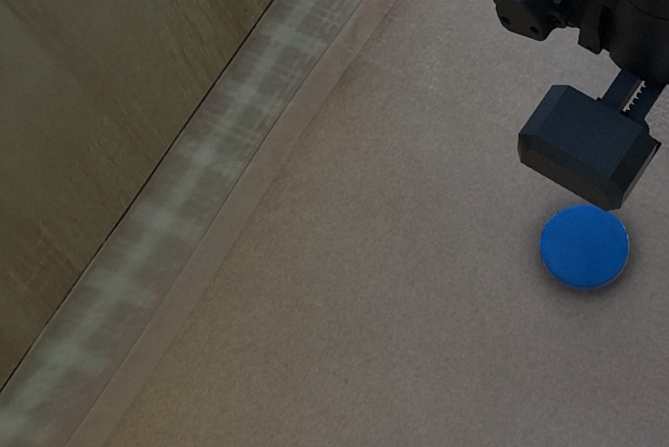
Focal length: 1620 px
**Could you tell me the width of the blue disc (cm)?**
5.4 cm

